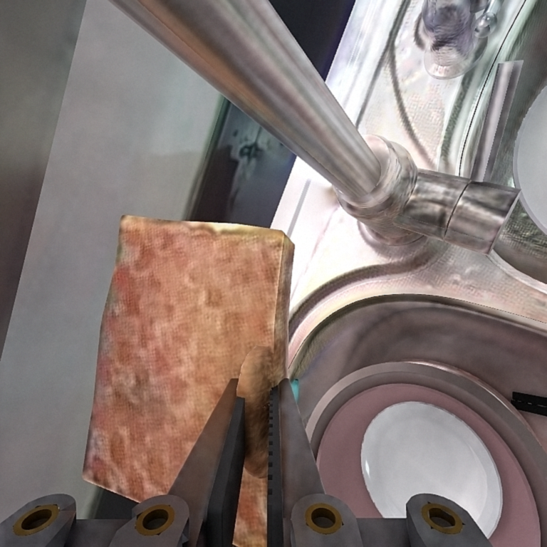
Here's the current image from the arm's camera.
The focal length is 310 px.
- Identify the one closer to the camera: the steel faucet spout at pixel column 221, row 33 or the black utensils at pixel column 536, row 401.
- Of the black utensils at pixel column 536, row 401 and the steel faucet spout at pixel column 221, row 33, the one nearer the lens is the steel faucet spout.
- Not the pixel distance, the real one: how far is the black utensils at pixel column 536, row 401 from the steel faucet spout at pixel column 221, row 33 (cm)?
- The real-world distance between the black utensils at pixel column 536, row 401 and the steel faucet spout at pixel column 221, row 33 is approximately 40.2 cm.
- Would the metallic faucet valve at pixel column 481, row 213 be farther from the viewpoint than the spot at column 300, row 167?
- no
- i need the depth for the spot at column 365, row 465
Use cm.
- Looking through the camera, the spot at column 365, row 465 is about 30.6 cm away.
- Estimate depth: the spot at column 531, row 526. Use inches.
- The spot at column 531, row 526 lies at roughly 8.8 in from the camera.
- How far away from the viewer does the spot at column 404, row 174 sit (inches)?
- The z-distance from the camera to the spot at column 404, row 174 is 6.2 in.
